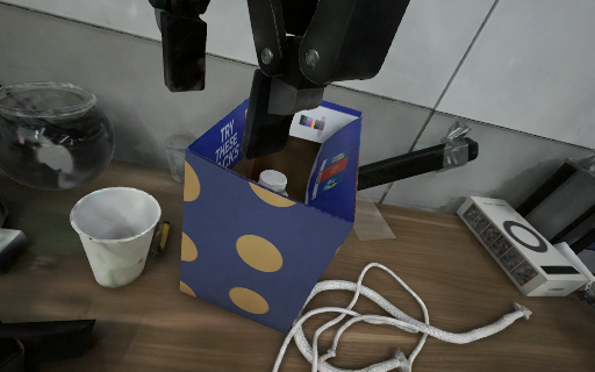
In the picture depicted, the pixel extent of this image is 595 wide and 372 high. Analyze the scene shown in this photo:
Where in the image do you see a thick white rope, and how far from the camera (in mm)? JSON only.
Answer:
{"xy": [425, 329], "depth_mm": 395}

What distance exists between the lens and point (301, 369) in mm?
332

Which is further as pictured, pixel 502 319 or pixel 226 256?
pixel 502 319

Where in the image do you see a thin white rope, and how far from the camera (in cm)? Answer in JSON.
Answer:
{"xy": [400, 323], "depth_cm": 38.1}

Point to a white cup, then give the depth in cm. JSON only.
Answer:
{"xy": [104, 229], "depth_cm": 35.8}

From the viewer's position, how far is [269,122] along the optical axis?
108 millimetres

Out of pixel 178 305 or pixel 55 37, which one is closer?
pixel 178 305

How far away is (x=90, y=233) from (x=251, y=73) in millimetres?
355

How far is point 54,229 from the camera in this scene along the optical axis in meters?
0.396

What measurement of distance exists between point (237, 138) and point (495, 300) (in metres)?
0.543

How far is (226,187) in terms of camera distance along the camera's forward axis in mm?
239

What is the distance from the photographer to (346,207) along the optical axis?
0.243m

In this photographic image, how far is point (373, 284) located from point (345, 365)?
0.474 ft

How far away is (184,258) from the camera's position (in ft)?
1.069

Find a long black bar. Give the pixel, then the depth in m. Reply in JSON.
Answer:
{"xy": [404, 167], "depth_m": 0.588}

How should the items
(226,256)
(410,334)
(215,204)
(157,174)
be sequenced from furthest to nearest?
(157,174), (410,334), (226,256), (215,204)

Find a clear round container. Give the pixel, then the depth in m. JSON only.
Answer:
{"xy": [78, 142], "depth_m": 0.409}

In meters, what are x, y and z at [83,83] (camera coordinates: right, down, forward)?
(-0.398, -0.191, 0.494)

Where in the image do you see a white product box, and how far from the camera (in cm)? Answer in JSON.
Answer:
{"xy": [531, 256], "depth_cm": 52.9}

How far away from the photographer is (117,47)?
0.459 metres

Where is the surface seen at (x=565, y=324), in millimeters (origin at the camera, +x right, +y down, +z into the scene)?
(491, 255, 488)

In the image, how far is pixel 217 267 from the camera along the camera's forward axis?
31.4 centimetres

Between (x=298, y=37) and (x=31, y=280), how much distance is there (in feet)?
1.483
